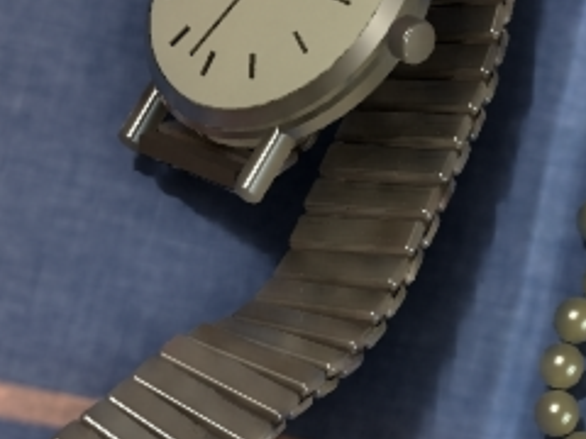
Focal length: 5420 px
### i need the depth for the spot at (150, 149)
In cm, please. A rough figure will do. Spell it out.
fifty-three centimetres

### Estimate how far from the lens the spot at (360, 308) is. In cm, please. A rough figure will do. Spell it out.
fifty-one centimetres

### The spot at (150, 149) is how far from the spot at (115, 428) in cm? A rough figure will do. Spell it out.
four centimetres

